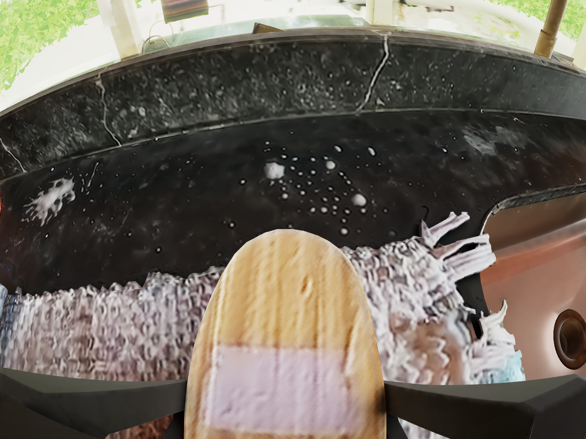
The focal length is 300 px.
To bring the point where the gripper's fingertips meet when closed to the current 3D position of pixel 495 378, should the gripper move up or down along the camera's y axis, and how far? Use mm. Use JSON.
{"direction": "down", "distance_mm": 21}

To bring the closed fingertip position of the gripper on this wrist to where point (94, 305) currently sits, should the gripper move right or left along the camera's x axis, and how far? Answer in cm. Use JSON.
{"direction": "left", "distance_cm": 12.0}

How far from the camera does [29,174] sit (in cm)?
23.2

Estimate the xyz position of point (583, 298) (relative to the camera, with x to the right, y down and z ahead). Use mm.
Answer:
(424, 115, 270)

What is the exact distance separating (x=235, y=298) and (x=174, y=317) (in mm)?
75

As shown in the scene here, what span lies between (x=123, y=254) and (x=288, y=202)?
0.118 m

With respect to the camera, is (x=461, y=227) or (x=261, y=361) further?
(x=461, y=227)

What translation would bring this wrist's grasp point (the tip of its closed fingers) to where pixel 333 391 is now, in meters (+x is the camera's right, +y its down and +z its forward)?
(0.014, -0.015, -0.018)

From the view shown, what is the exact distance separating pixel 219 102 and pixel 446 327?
0.753 ft

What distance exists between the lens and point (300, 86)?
22.6 centimetres

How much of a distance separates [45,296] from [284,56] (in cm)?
24.8

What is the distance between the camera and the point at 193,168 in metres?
0.219

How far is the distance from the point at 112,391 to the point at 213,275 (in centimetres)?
11.6

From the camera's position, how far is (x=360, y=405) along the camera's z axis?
74 millimetres

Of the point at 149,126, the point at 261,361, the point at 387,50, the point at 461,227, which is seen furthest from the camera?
the point at 149,126

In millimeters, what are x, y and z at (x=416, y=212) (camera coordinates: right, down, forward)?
(84, -5, 190)

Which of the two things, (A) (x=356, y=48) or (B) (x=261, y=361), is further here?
(A) (x=356, y=48)

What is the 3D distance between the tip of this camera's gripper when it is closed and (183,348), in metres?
0.069

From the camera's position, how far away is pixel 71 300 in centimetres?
14.9

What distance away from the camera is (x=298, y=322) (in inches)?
3.51

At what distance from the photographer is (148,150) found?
0.772 feet

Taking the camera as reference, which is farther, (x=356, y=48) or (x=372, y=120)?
(x=372, y=120)

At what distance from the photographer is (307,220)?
0.188 meters

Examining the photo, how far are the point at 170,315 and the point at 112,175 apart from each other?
146 millimetres

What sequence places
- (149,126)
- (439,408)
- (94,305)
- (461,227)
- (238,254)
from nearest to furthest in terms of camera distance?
1. (439,408)
2. (238,254)
3. (94,305)
4. (461,227)
5. (149,126)

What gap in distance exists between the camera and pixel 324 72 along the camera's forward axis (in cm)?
21.7

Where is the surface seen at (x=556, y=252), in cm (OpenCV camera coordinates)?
(37.8, 4.8, 30.3)
